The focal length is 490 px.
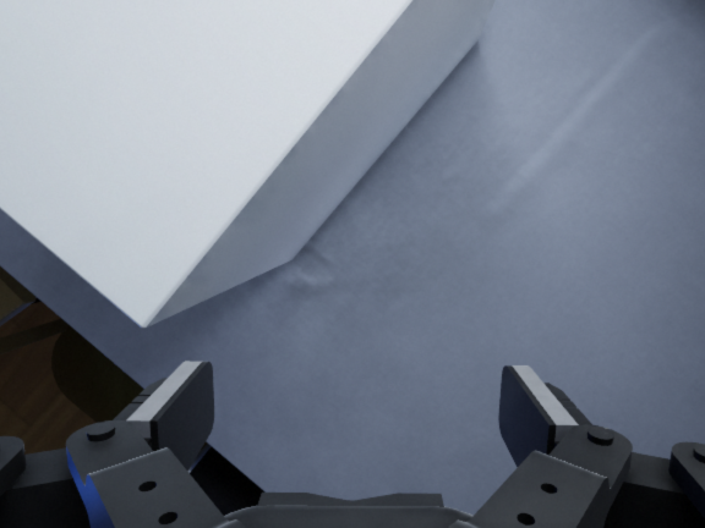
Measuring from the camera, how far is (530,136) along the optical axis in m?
0.41

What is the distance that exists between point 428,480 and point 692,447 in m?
0.40

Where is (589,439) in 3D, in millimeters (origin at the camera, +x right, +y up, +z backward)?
(48, -36, -96)

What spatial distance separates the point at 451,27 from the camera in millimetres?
265

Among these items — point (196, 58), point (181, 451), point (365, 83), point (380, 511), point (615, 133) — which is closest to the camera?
point (380, 511)

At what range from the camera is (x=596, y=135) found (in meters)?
0.40

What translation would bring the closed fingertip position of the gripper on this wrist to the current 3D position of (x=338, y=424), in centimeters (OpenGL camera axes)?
(-1.5, -11.3, -30.6)

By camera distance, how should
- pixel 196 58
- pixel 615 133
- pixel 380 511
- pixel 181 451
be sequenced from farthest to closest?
1. pixel 615 133
2. pixel 196 58
3. pixel 181 451
4. pixel 380 511

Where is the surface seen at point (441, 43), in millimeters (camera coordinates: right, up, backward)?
(51, 126, -275)

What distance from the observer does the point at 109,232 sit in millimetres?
193

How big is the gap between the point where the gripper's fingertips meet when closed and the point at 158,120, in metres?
0.12

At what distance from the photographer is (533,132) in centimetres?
40.6

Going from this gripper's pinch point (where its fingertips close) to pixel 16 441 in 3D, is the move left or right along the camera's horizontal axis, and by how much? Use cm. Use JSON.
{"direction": "left", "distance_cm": 6.6}

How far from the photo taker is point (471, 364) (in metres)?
0.43

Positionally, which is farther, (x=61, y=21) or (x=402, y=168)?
(x=402, y=168)

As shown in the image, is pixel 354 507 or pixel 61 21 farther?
pixel 61 21

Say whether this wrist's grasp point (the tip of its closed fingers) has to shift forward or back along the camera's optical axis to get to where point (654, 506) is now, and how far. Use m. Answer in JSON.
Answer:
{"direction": "back", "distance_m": 0.060}

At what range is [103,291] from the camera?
196 millimetres

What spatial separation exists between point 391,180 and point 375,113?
0.532 ft

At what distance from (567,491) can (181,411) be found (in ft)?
0.29

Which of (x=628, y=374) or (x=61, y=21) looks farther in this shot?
(x=628, y=374)

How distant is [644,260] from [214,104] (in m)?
0.38

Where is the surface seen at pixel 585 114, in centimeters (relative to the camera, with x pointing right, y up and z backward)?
(19.7, 12.7, -39.9)

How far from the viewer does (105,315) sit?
469 mm

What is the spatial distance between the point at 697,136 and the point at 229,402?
0.47 m

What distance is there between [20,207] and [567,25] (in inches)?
15.93

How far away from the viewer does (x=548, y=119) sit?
403mm
